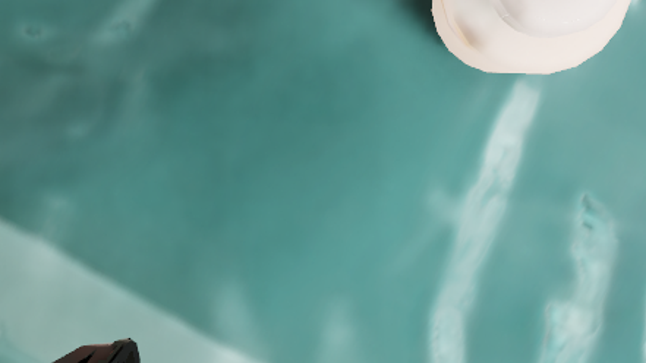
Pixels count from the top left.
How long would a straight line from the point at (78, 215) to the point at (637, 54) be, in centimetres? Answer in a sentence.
The direct distance between the point at (78, 215) and the point at (637, 54) works out to 15.2cm.

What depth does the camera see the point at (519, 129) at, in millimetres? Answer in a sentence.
The estimated depth of the point at (519, 129) from the camera is 258mm.

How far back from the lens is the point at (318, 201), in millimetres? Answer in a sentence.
The depth of the point at (318, 201) is 263mm.

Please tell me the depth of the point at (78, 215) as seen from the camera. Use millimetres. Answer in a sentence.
The point at (78, 215) appears at a camera distance of 268mm.

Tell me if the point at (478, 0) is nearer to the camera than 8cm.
no

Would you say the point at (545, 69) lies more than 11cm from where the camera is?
yes

